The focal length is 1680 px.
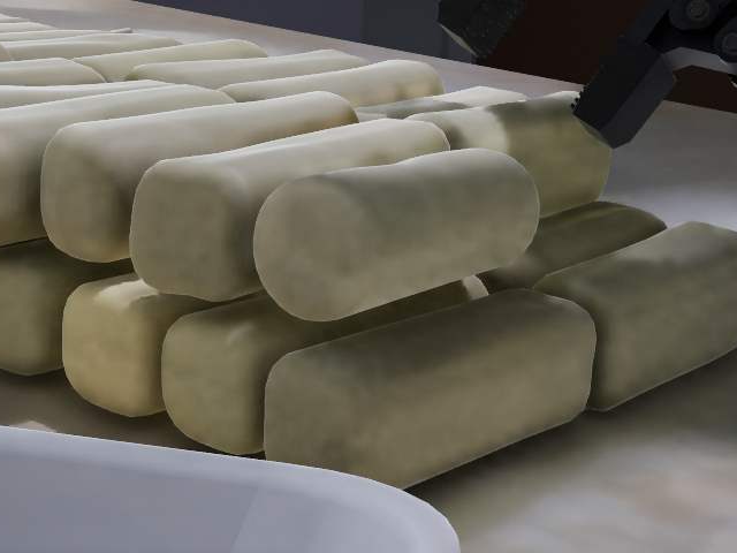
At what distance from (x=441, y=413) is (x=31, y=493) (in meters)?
0.083

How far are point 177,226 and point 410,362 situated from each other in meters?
0.043

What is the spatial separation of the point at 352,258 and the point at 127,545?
68 millimetres

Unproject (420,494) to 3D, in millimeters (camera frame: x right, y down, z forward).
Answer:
(8, 35, 268)

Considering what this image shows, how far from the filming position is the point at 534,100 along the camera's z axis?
35.0 cm

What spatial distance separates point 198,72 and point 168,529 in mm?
201

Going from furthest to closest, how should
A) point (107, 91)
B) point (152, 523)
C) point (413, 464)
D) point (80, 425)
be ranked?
point (107, 91) → point (80, 425) → point (413, 464) → point (152, 523)

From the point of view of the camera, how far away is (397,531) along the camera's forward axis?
0.606 feet

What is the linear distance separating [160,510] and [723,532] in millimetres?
101

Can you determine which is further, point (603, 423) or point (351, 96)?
point (351, 96)

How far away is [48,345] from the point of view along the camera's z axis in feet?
1.004

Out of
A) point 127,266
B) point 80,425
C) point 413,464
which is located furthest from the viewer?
point 127,266

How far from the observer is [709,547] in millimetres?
253

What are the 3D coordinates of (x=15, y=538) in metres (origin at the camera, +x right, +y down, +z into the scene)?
(-0.041, 0.031, 0.198)

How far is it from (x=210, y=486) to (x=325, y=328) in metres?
0.088

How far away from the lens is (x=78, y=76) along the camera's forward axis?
14.85 inches

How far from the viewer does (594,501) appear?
26.9cm

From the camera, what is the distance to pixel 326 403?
25.4cm

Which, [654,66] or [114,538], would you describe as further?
[654,66]

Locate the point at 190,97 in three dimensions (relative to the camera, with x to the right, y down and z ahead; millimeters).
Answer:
(-35, -36, 334)

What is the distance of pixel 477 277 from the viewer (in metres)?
0.320

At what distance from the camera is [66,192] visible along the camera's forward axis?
0.289m

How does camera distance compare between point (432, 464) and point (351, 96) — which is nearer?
point (432, 464)
